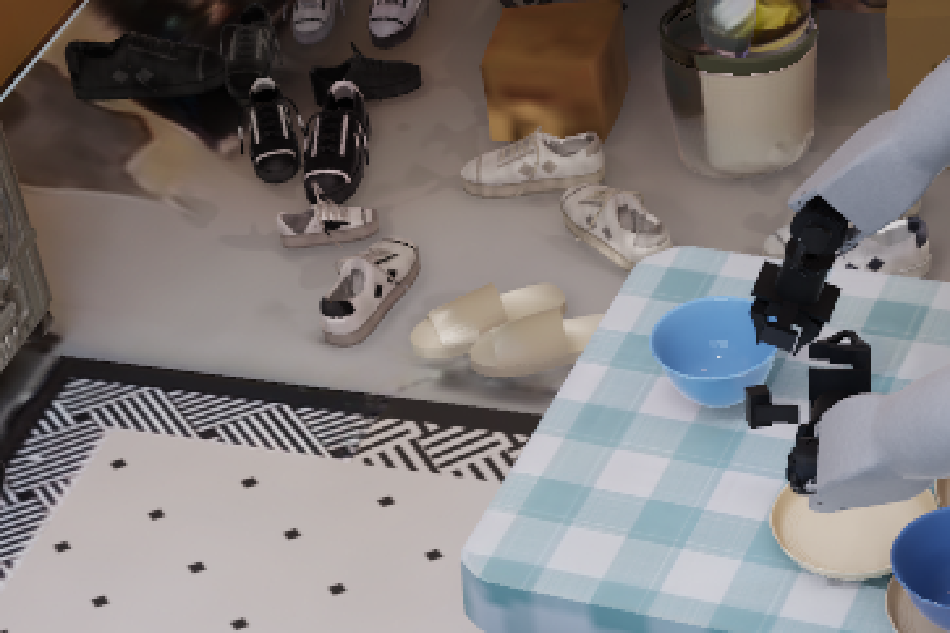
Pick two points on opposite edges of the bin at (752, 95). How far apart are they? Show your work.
True size ≈ 25.4 cm
Edges: (662, 53), (815, 53)
Size in the image = 815 − 662 = 153 px
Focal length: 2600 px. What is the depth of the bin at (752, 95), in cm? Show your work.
Distance = focal length × true size ÷ size in the image = 2600 × 25.4 ÷ 153 = 431.6 cm
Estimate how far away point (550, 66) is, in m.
4.55
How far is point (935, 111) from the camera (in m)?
2.95
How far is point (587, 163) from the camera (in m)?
4.50
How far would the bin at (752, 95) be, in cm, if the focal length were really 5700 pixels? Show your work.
Distance = focal length × true size ÷ size in the image = 5700 × 25.4 ÷ 153 = 946.3 cm
